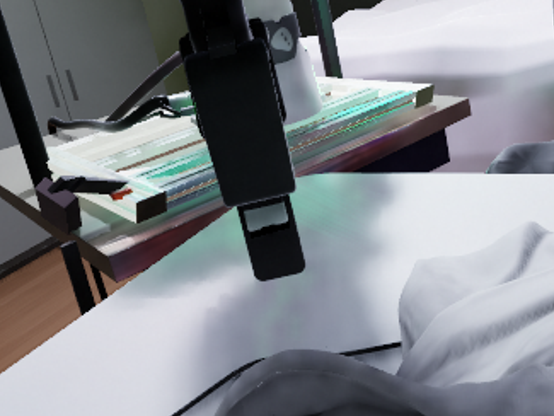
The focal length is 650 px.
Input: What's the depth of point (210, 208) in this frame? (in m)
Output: 0.793
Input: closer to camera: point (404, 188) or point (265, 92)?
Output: point (265, 92)
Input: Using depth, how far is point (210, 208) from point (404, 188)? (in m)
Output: 0.233
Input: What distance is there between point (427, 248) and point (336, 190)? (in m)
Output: 0.198
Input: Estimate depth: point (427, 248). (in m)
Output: 0.581
